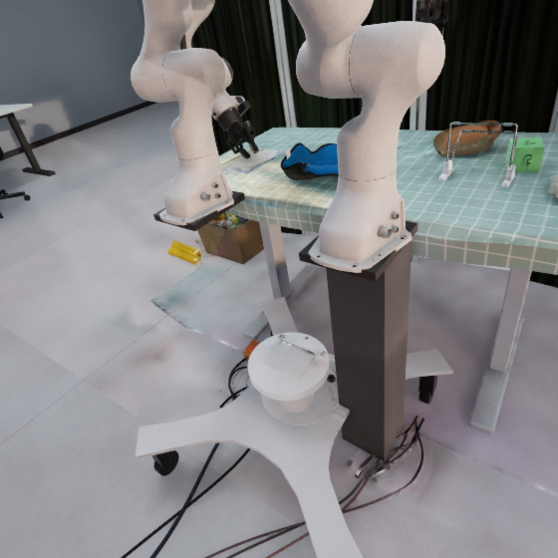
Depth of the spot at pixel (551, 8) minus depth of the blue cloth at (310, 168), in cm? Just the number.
17.4
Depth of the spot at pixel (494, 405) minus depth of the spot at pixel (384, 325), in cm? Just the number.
39.1
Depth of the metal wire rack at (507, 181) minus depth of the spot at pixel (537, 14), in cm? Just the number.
-31.2
